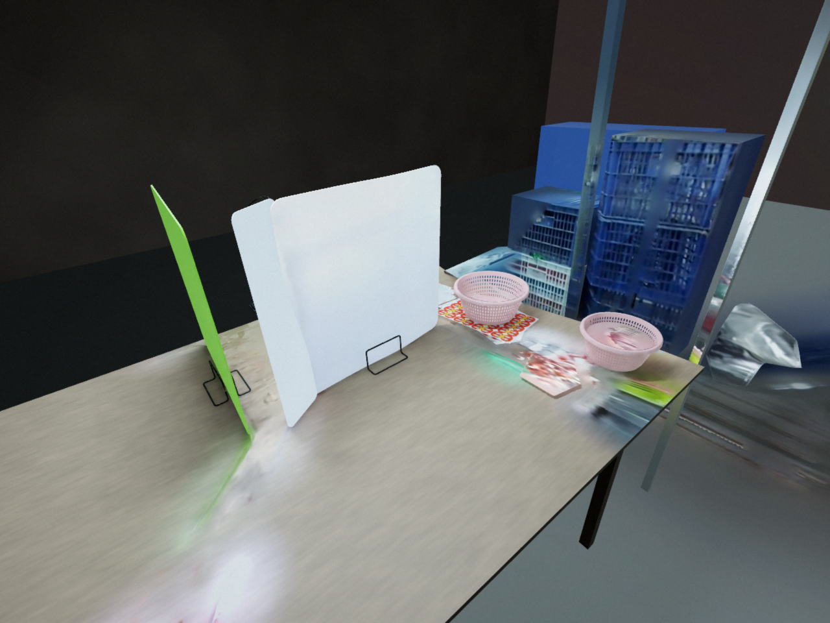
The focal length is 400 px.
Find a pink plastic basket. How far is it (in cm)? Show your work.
Position in the image: (484, 305)
Opposite edges: (459, 297), (526, 297)
Size in the image = 526 - 459 = 67 px
Physical size ≈ 25.7 cm
Distance = focal length × physical size / size in the image = 400 × 25.7 / 67 = 153.4 cm
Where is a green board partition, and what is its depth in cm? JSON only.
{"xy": [183, 243], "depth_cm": 86.2}
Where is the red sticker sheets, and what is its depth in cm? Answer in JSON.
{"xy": [450, 312], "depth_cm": 171.5}
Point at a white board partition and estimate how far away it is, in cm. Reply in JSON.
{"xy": [351, 257], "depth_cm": 119.2}
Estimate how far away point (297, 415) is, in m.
1.189
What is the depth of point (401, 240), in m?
1.300
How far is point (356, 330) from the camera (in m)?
1.316
